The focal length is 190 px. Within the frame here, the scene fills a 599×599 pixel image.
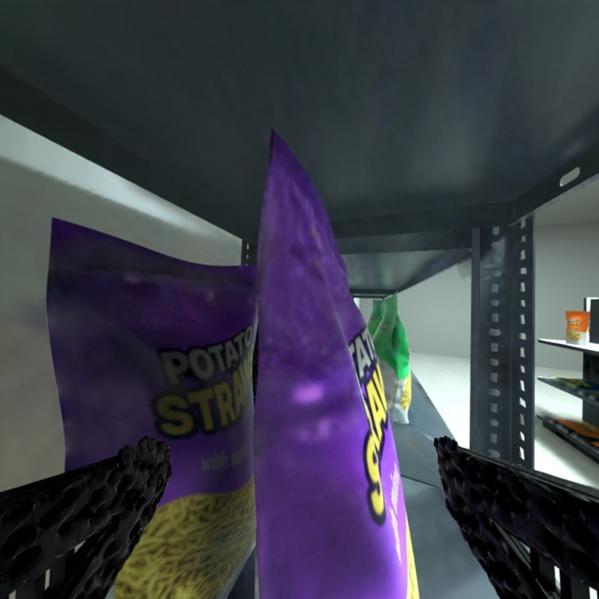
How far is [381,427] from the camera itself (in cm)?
12.0

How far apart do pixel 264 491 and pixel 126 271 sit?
0.131 metres

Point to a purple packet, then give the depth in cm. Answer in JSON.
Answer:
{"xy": [307, 305], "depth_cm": 6.8}

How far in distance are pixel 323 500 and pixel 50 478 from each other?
0.073 m

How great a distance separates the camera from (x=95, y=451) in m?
0.111

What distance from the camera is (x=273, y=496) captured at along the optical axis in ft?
0.203

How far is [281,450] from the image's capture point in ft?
0.211

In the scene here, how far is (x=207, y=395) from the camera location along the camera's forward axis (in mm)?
105

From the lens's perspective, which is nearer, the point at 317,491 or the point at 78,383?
the point at 317,491

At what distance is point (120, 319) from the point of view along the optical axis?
102mm

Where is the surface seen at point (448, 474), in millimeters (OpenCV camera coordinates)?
(47, 55, 61)

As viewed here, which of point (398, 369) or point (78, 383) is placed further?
point (398, 369)

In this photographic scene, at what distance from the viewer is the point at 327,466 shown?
0.068 meters

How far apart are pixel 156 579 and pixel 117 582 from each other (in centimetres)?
1.9

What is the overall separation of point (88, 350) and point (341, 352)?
0.131 meters

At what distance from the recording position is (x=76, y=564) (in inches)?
1.72

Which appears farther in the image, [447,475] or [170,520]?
[170,520]

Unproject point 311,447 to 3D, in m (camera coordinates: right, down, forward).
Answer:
(0.004, 0.052, 0.067)
